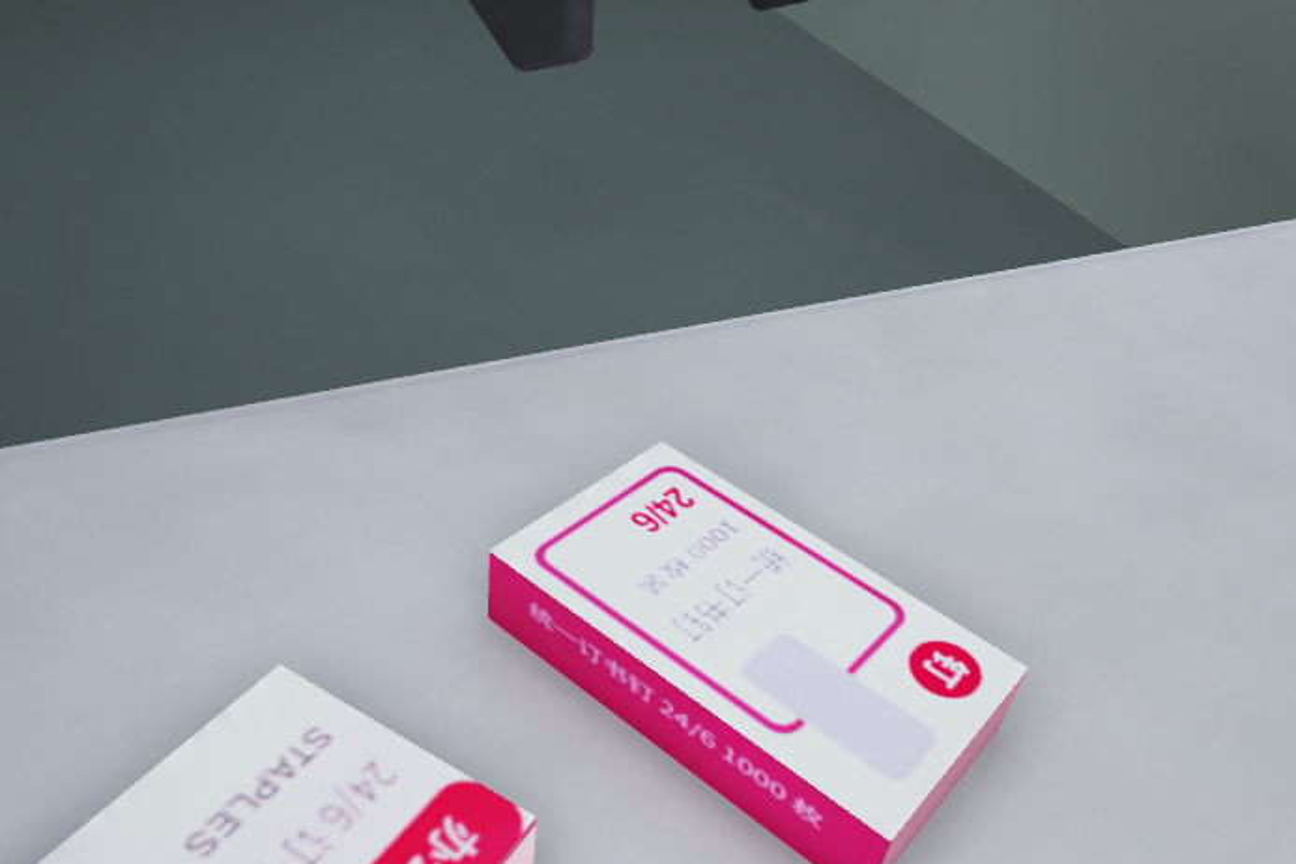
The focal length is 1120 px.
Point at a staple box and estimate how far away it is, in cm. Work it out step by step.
Pixel: (653, 627)
Edges: (568, 499), (951, 790)
Size in the image = √((951 − 568)² + (790 − 499)²) = 481 px
Actual size ≈ 6.9 cm
Distance = focal length × actual size ÷ size in the image = 1120 × 6.9 ÷ 481 = 16.1 cm
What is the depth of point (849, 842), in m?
0.136
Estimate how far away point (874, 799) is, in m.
0.135
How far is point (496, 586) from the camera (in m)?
0.160
